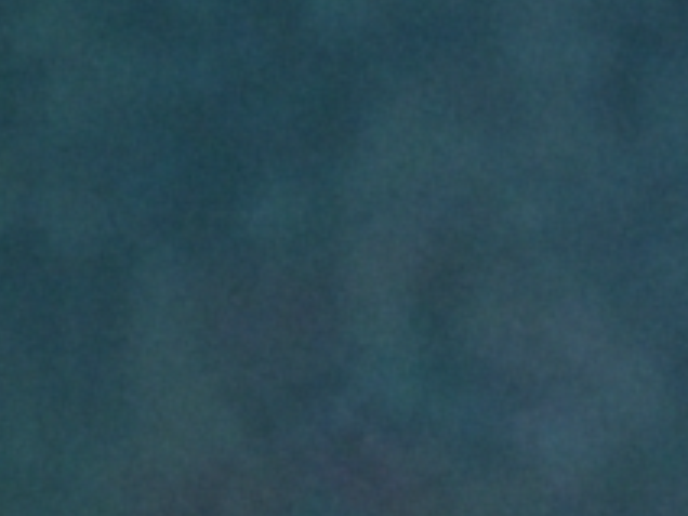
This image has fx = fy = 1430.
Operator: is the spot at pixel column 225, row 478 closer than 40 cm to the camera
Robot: yes
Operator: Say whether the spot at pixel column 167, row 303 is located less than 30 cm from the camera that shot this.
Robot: yes
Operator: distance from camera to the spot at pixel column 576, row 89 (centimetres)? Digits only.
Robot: 18.1
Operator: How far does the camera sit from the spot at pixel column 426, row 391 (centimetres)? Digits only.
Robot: 17.7
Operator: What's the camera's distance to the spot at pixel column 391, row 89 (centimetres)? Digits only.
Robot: 18.5
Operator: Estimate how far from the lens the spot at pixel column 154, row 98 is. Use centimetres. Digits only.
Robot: 18.9
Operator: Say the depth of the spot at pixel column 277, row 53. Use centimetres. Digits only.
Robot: 18.8
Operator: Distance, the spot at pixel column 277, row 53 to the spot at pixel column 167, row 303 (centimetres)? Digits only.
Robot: 3.5
